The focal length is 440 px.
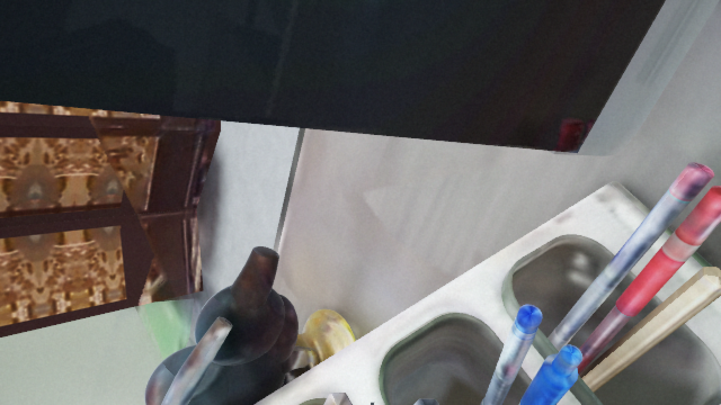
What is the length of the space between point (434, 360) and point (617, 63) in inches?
7.52

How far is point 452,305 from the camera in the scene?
19.4cm

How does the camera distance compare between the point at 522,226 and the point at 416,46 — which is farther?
the point at 522,226

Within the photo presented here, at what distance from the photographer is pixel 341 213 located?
39.1 cm

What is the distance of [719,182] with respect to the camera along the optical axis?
0.201 metres

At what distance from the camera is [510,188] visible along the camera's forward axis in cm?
27.4

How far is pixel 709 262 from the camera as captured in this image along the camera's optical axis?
0.206m

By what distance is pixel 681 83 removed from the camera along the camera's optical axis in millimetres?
208

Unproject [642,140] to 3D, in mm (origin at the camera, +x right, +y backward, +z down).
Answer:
(142, -221, -32)

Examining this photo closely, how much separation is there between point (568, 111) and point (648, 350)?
5.31 inches

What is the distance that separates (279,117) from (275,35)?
14 mm

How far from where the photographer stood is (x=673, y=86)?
0.210 metres

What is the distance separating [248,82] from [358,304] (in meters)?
0.335

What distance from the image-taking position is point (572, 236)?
203 mm

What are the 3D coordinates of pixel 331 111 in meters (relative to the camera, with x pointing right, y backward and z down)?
(-0.005, -0.081, -0.017)

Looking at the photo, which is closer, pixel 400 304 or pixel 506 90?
pixel 506 90

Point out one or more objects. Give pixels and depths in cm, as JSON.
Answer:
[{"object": "clear pen", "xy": [700, 176], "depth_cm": 15.3}, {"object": "blue click pen", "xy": [567, 361], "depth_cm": 13.3}, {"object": "colouring pencil", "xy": [688, 303], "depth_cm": 17.0}]

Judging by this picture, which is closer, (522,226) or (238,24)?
(238,24)
